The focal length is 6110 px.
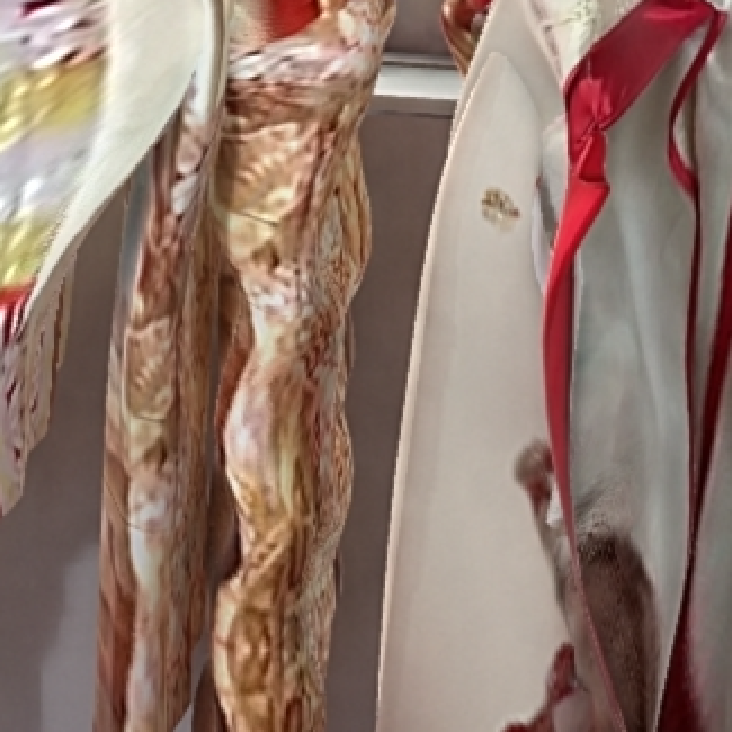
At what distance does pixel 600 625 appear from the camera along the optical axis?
392.4 centimetres

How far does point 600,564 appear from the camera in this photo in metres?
3.92

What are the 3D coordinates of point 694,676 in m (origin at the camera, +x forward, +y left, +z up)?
(4.043, -0.217, -0.205)

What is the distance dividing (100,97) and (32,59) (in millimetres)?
51

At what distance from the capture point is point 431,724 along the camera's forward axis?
4005 mm

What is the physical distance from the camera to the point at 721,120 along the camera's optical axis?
3922 mm

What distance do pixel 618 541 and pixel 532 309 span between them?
167 mm

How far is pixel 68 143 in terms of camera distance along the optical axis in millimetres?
3986

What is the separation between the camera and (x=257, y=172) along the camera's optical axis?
402.9cm

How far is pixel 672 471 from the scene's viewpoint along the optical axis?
3935 mm

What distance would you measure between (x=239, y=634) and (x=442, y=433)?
0.33 meters

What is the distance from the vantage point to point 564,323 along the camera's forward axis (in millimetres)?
3842

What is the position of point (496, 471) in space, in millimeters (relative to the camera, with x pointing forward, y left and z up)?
(3916, -84, -68)

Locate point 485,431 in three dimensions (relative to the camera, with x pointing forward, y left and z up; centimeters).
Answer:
(390.8, -7.6, -4.2)

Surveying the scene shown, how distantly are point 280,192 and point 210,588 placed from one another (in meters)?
0.34

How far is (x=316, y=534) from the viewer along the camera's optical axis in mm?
4183

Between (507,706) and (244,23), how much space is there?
0.47 meters
